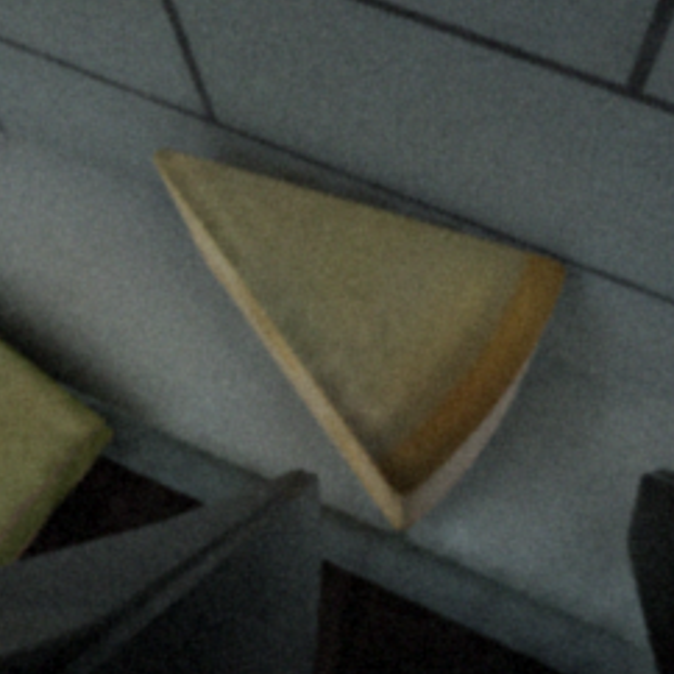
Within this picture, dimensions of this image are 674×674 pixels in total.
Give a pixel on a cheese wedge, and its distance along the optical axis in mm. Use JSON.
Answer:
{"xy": [371, 299], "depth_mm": 115}

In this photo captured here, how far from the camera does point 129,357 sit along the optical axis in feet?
0.501

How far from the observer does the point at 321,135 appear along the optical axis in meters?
0.114

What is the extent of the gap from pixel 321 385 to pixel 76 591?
7.2cm

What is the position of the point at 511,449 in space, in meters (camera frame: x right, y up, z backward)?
(0.027, -0.017, -0.144)

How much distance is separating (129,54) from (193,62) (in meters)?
0.011

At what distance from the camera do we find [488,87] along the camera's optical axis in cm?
8.9

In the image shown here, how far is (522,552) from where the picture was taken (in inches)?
5.47

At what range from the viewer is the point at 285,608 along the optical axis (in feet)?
0.238

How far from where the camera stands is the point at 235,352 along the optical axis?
0.152m

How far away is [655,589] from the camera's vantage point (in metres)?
0.090

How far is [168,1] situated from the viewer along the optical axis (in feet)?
0.332

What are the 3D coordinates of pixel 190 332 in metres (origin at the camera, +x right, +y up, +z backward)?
(-0.023, 0.001, -0.153)

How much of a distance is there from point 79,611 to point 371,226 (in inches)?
3.39

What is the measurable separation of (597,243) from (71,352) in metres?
0.087
